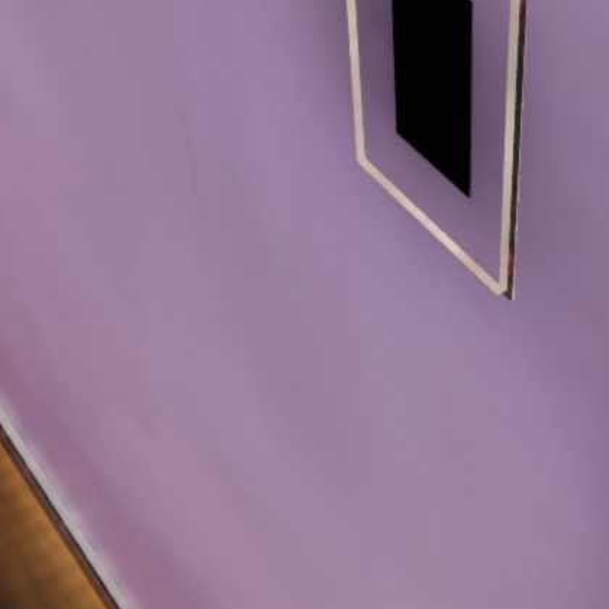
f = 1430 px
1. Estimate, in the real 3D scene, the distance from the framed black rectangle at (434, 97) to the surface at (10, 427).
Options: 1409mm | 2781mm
1409mm
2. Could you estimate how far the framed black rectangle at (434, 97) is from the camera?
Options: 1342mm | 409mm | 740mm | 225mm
409mm
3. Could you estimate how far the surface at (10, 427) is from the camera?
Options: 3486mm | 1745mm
1745mm
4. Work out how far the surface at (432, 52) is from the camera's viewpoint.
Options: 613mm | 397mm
397mm
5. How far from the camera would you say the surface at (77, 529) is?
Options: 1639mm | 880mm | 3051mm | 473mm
1639mm
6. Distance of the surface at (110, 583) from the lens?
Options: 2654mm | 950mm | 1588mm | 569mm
1588mm
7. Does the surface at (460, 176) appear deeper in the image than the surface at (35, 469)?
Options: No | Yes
No
